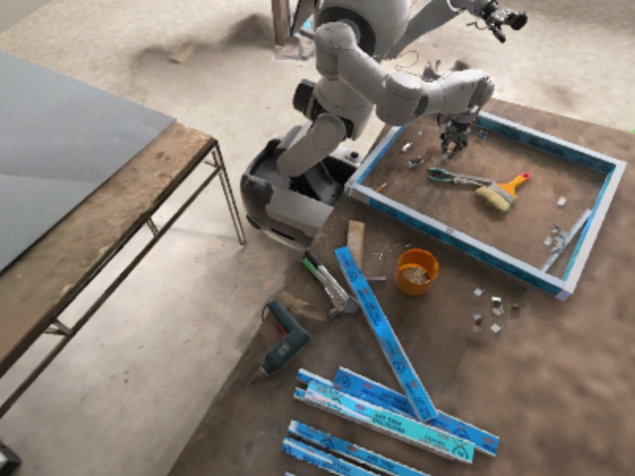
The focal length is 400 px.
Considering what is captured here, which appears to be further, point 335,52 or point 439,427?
point 335,52

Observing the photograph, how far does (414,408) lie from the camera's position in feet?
3.331

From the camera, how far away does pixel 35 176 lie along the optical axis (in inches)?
60.68

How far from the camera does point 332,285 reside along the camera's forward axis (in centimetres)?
123.4

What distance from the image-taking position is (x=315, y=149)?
1.805m

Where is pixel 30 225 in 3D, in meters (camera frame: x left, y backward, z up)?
(1.058, -1.406, 0.047)

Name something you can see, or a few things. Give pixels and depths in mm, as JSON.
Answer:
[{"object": "dark teal electric drill", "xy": [270, 364], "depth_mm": 1070}, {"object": "long blue filmed tube", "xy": [381, 326], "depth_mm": 1129}]

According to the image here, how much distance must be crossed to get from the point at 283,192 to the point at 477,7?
1105mm

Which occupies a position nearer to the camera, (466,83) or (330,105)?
(466,83)

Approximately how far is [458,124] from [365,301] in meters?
0.644

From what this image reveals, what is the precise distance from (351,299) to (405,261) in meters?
0.215

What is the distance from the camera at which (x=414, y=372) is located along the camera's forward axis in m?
1.058

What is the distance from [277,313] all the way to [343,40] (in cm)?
80.2

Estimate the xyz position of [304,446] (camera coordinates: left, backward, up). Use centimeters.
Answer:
(3.4, -97.8, -52.3)

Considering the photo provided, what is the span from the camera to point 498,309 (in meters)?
1.212

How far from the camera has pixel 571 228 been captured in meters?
1.372

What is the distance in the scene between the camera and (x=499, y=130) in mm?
1607

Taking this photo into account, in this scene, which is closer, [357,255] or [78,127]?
[357,255]
